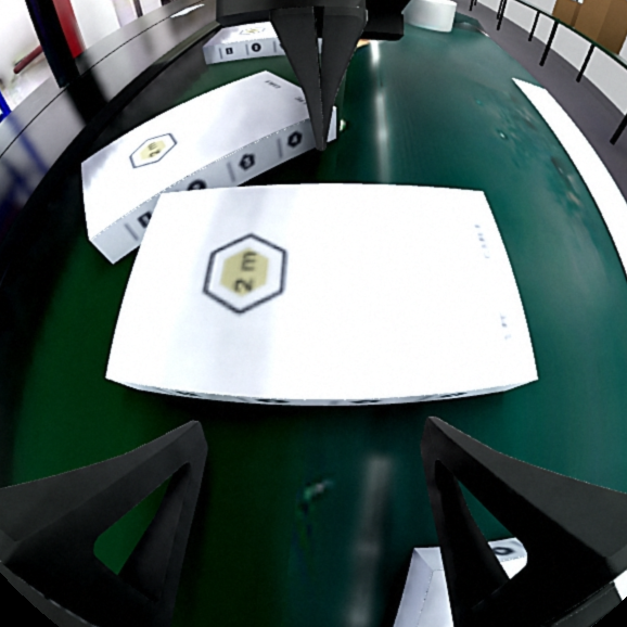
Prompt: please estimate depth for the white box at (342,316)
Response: 12.1 centimeters

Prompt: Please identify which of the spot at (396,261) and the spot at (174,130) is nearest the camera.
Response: The spot at (396,261)

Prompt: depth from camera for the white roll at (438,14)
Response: 32.7 centimeters

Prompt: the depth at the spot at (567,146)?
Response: 20.9 centimeters

